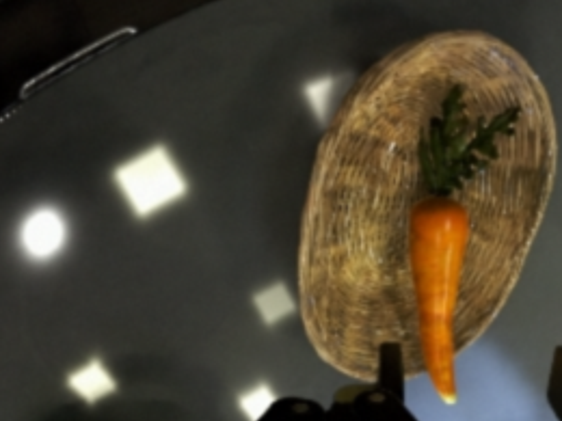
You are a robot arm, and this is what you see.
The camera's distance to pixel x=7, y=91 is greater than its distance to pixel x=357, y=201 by 28 in.
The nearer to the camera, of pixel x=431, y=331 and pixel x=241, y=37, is pixel x=241, y=37.
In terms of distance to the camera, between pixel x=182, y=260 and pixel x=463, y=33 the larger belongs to pixel x=182, y=260.
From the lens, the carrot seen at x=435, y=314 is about 12 in away.
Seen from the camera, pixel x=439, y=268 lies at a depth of 11 in.
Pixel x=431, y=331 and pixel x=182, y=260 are 6 in apart.
